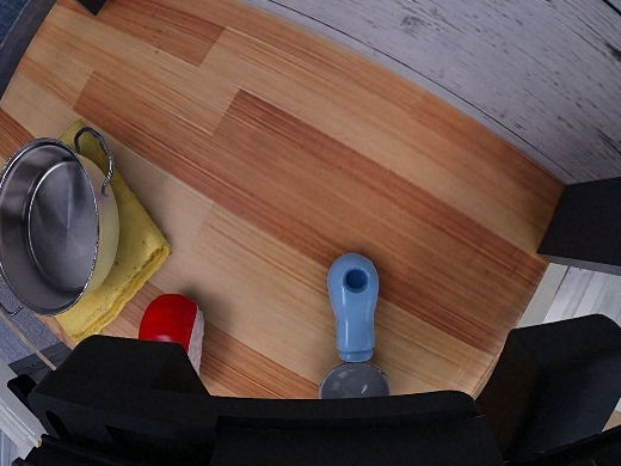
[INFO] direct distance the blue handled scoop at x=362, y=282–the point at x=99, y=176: 153 mm
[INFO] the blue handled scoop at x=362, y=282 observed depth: 176 mm
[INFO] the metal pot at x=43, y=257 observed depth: 194 mm
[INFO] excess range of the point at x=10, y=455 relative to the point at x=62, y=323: 70 mm
